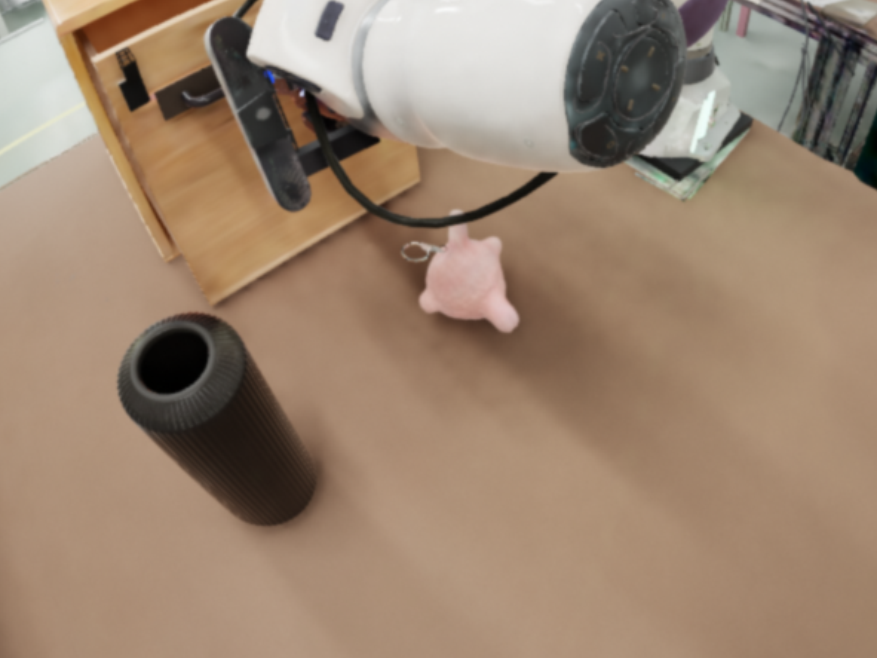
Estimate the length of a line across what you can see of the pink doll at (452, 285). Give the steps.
Real size ≈ 8.0 cm
Edge pixels: (421, 293), (502, 273)
Size in the image = sqrt((502 - 421)^2 + (293 - 273)^2) = 83 px
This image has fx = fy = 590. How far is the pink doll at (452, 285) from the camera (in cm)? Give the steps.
Distance = focal length * real size / size in the image = 590 * 8.0 / 83 = 56.9 cm
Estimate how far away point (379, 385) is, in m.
0.56
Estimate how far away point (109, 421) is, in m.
0.55
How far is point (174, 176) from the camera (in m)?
0.52
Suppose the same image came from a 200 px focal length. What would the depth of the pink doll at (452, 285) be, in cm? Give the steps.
Distance = focal length * real size / size in the image = 200 * 8.0 / 83 = 19.3 cm
